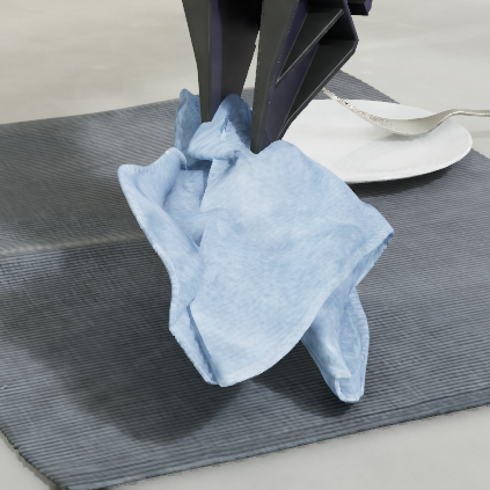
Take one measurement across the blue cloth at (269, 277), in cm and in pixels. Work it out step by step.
Actual size ~ 12.4 cm
Edge pixels: (131, 164), (367, 356)
Size in pixels = sqrt((367 - 131)**2 + (356 - 164)**2) = 304 px
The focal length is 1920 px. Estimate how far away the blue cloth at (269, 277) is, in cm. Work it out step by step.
Distance from the camera = focal length * actual size / size in pixels = 1920 * 12.4 / 304 = 78.3 cm
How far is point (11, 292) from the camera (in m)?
0.861
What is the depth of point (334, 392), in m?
0.740
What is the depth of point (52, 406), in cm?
75.4
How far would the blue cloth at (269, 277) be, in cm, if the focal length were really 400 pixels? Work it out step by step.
Distance from the camera = focal length * actual size / size in pixels = 400 * 12.4 / 304 = 16.3 cm
